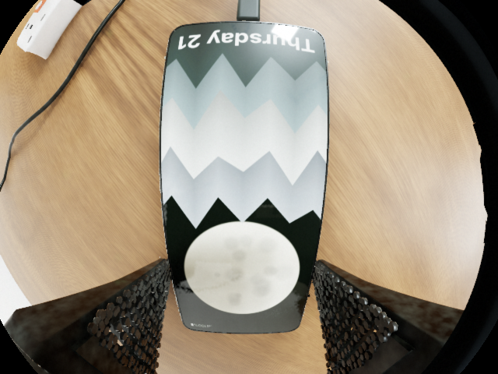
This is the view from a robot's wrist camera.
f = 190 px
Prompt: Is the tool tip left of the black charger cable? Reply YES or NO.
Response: NO.

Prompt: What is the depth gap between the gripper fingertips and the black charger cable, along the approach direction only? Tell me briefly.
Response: 0.043m.

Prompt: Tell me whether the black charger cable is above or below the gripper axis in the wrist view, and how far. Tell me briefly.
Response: Estimate: 0.164m up.

